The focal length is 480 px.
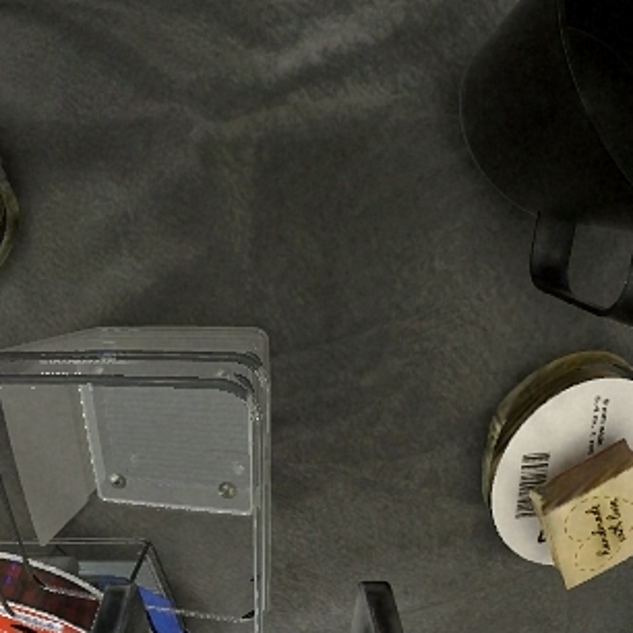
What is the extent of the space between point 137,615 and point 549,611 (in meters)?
0.258

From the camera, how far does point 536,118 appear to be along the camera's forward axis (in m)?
0.103

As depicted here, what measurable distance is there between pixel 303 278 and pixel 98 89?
0.123 meters

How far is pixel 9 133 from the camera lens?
180 millimetres

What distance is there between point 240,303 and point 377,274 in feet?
0.187

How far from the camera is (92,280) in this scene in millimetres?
196

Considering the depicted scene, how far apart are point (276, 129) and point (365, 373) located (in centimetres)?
10.5

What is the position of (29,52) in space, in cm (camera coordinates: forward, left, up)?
(17.4, 12.4, 13.4)

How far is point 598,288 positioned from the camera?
188 millimetres

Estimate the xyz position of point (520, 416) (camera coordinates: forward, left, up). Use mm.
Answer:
(190, -88, -39)

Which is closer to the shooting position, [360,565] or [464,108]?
[464,108]

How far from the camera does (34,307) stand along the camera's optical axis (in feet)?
0.655

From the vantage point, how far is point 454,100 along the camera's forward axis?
176 mm

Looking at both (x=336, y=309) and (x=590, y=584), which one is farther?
(x=590, y=584)

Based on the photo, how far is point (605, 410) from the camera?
0.580 feet

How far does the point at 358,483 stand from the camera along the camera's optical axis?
0.694 feet

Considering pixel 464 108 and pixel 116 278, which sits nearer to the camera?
pixel 464 108
